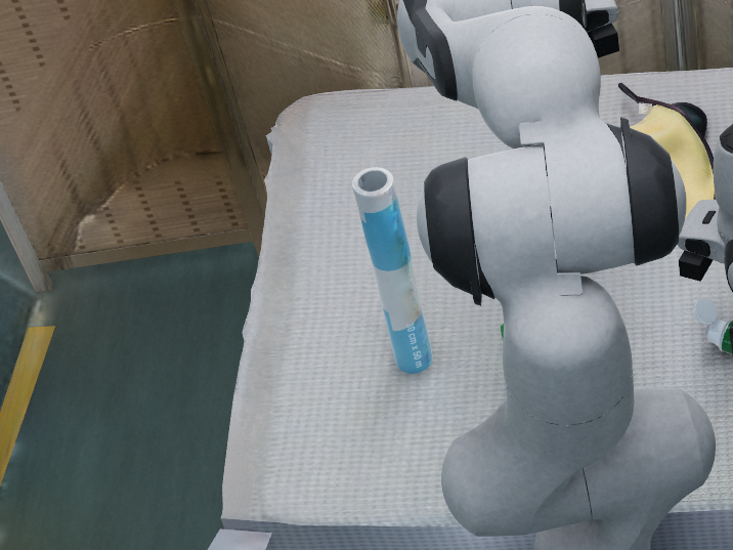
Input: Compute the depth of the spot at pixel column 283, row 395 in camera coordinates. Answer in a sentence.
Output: From the lens, the spot at pixel column 283, row 395 is about 2.55 meters away.
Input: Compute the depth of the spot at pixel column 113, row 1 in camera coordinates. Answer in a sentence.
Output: From the lens, the spot at pixel column 113, row 1 is about 3.33 meters away.
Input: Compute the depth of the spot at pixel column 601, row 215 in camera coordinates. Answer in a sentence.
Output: From the lens, the spot at pixel column 601, row 215 is about 1.69 meters away.
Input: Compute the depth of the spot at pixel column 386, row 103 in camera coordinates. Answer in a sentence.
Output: From the lens, the spot at pixel column 386, row 103 is about 2.88 meters away.
